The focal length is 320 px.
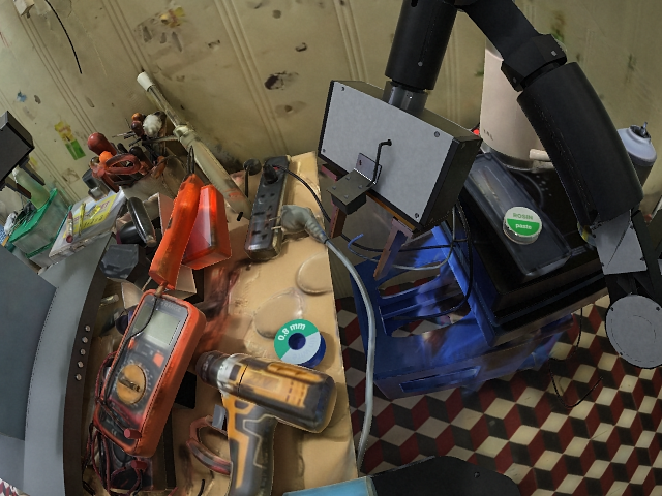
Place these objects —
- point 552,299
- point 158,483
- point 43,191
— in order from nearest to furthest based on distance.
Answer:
point 158,483 → point 552,299 → point 43,191

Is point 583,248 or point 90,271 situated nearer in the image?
point 583,248

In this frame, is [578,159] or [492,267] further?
[492,267]

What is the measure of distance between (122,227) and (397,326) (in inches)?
32.61

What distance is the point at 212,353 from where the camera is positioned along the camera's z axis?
0.341 meters

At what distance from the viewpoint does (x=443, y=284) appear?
0.988 metres

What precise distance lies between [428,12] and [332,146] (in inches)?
6.15

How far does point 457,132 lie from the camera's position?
216mm

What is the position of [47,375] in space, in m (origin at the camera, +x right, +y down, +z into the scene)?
(-0.466, 0.210, 0.346)

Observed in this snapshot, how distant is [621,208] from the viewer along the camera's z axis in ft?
0.498

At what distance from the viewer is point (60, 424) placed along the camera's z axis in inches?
11.34

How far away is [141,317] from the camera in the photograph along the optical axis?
32.5 cm

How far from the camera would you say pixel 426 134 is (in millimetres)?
218

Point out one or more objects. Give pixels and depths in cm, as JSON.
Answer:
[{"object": "cordless drill", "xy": [252, 416], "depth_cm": 28.7}, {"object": "black cooker", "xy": [528, 319], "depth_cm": 43.8}, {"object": "orange digital multimeter", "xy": [148, 355], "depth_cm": 29.8}]

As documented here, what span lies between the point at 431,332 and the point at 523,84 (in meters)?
0.531

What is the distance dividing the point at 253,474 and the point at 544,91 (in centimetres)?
40.0

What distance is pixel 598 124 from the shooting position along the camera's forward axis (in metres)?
0.150

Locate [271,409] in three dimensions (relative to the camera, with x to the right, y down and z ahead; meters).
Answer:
(-0.060, 0.162, 0.288)
